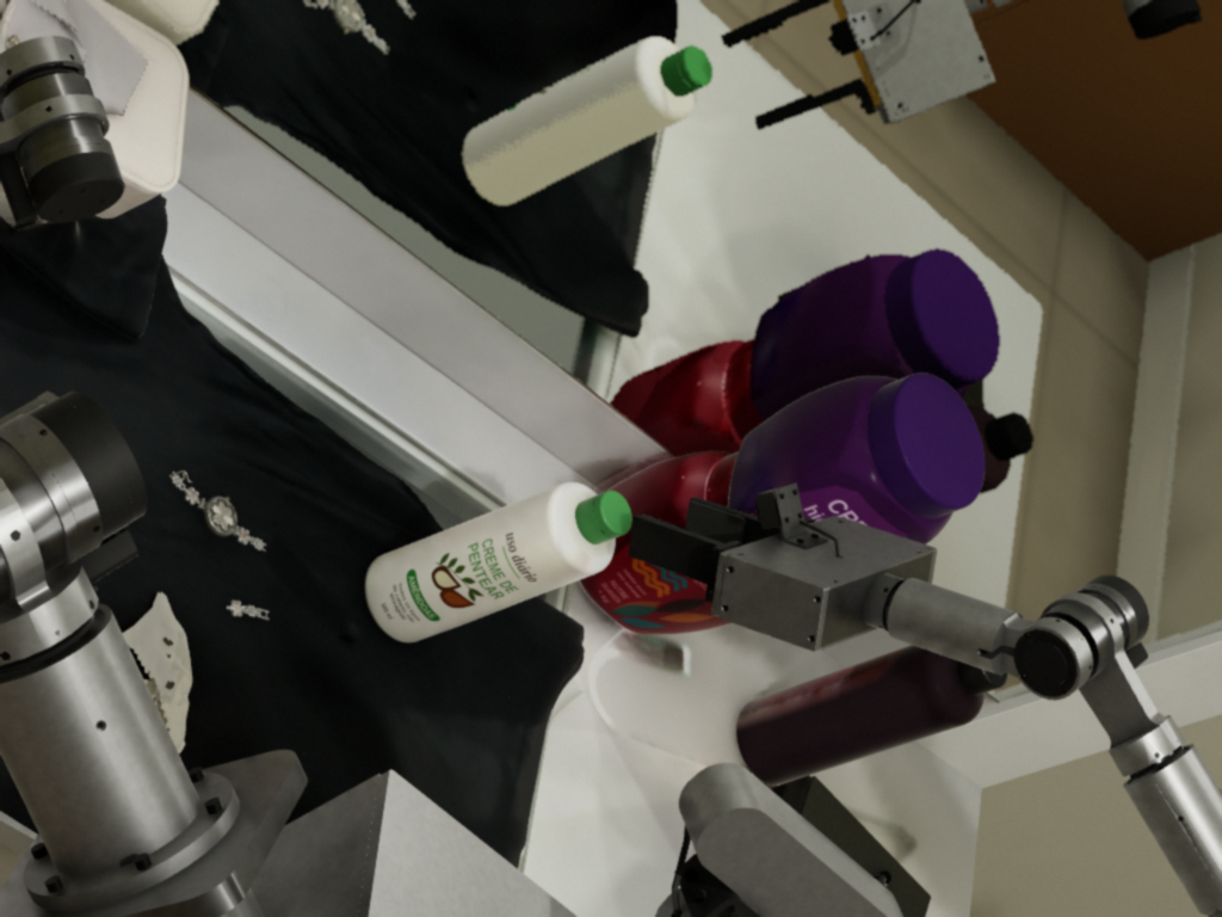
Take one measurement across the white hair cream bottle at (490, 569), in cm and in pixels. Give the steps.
Real span ≈ 6.6 cm
Opposite edges: (470, 519), (505, 607)
Span in the image = √((505 − 470)² + (607 − 519)²) = 95 px
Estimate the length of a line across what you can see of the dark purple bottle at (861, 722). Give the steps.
Real span ≈ 6.9 cm
Opposite edges: (843, 668), (872, 754)
Span in the image = √((872 − 843)² + (754 − 668)²) = 91 px
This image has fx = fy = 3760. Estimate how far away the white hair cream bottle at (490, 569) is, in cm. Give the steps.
Depth = focal length × real span ÷ span in the image = 3760 × 6.6 ÷ 95 = 261.2 cm
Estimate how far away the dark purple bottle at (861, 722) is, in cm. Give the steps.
Depth = focal length × real span ÷ span in the image = 3760 × 6.9 ÷ 91 = 285.1 cm
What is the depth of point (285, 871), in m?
2.005
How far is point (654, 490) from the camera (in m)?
2.811
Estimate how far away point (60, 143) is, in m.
2.056
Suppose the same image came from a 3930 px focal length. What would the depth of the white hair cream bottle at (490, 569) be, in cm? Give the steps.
Depth = focal length × real span ÷ span in the image = 3930 × 6.6 ÷ 95 = 273.0 cm
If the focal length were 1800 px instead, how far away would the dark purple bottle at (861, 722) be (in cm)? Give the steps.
Depth = focal length × real span ÷ span in the image = 1800 × 6.9 ÷ 91 = 136.5 cm
